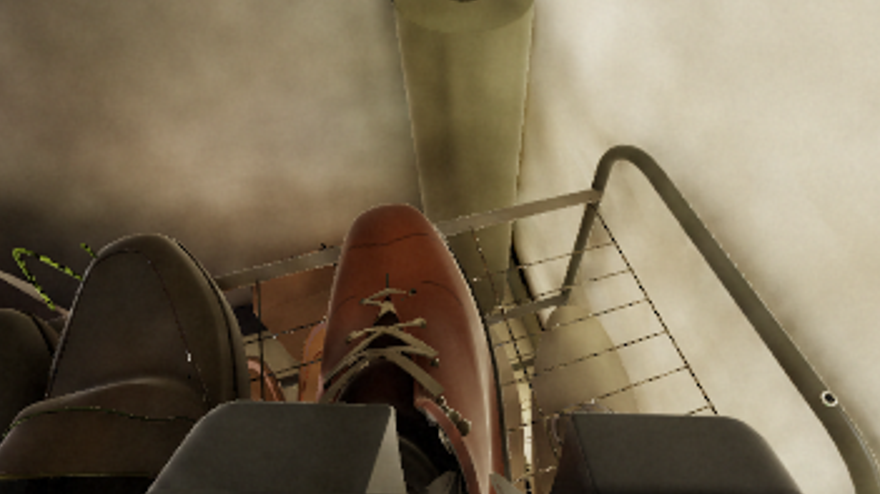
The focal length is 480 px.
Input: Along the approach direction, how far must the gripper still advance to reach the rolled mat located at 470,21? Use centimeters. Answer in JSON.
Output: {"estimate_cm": 37}
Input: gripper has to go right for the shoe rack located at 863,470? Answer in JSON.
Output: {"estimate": true}
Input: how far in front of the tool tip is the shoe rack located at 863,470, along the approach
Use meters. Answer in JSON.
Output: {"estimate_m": 0.06}
